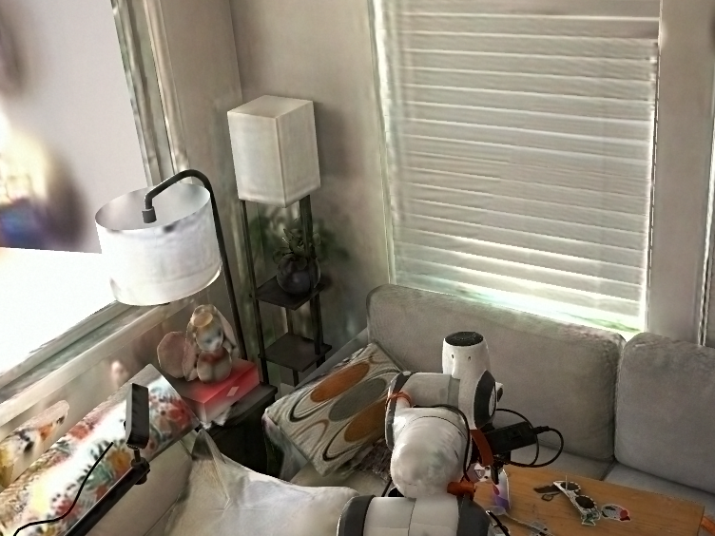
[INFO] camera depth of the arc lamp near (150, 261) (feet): 9.2
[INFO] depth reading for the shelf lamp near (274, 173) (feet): 10.8
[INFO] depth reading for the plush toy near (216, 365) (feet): 10.4
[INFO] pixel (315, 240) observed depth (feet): 11.7
